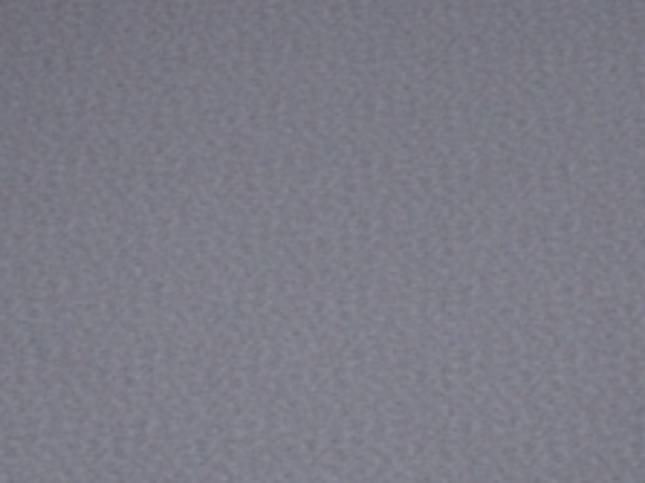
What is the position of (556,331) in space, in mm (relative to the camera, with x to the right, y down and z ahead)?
(360, 138, 5207)

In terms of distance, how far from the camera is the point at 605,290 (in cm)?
528.1

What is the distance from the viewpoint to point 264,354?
517.5 cm

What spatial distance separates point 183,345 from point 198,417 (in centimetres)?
16.8

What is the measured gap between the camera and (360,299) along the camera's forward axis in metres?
5.273

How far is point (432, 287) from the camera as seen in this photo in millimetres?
5293

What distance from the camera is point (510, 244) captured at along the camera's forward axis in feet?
17.631

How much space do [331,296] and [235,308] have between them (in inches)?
5.89

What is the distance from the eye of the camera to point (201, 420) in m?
5.059

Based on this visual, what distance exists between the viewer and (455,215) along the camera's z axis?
543.4 centimetres

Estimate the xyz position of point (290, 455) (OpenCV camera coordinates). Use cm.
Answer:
(-4.7, 31.4, 499.6)

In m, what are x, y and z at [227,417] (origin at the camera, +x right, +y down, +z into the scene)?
(-0.142, 0.262, 5.063)

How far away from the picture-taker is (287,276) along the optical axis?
209.45 inches

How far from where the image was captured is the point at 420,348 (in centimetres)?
518.0
